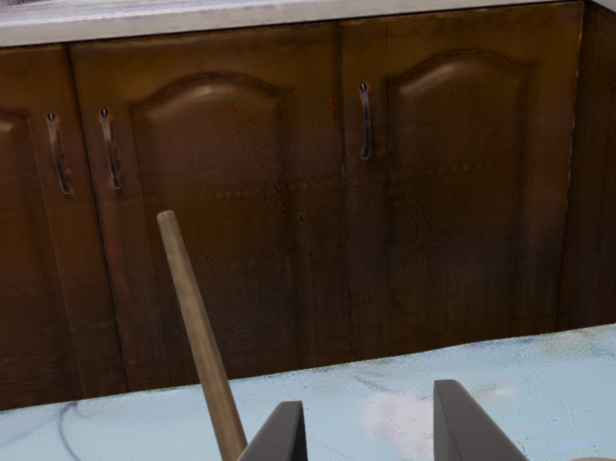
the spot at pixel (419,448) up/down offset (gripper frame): down 238 millimetres
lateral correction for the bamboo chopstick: left
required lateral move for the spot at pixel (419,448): right
